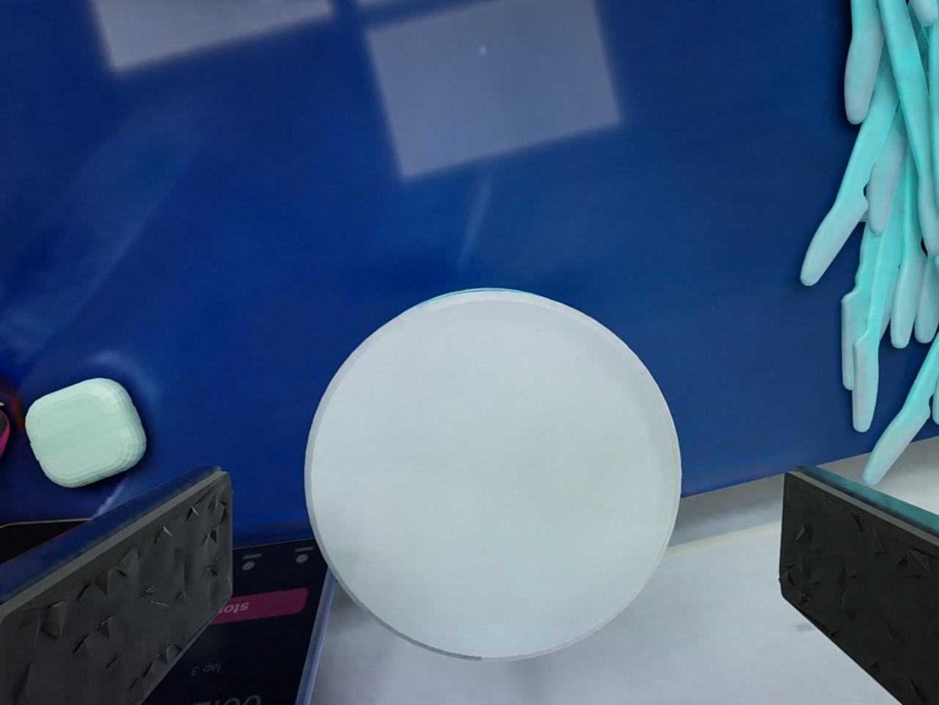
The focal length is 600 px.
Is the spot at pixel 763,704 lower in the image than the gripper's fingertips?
yes
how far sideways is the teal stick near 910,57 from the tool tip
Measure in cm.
right 17.6
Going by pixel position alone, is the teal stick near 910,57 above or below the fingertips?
above
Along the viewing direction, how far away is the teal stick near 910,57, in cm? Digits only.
24.9
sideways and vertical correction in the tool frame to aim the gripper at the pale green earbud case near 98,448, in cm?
left 16.9, then down 2.0
